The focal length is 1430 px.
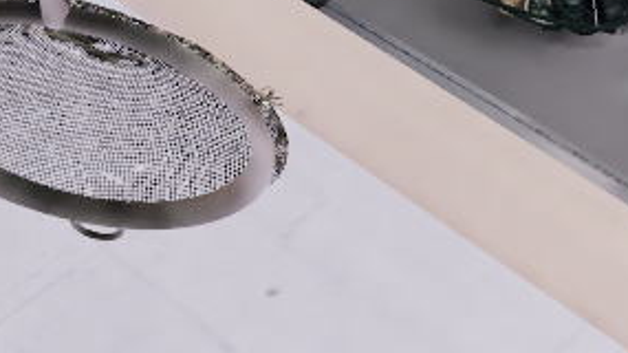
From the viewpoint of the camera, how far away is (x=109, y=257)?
69.6 centimetres

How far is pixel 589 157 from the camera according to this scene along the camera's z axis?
160.0 cm

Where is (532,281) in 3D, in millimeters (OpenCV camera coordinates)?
(108, 52, 720)

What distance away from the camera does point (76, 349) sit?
659 mm

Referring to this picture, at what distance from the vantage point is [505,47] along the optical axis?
175.8 cm

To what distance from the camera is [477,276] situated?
696 millimetres

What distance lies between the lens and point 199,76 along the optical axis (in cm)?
22.3

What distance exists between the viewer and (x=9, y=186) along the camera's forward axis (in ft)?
0.888

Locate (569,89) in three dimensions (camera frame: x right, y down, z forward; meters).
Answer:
(0.303, -0.104, 1.711)

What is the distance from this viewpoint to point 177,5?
85.4cm

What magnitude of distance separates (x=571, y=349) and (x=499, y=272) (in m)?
0.053

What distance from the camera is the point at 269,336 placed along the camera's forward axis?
668mm

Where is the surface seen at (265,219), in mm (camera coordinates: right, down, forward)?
(-24, 21, 716)

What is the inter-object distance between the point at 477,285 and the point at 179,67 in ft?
1.596
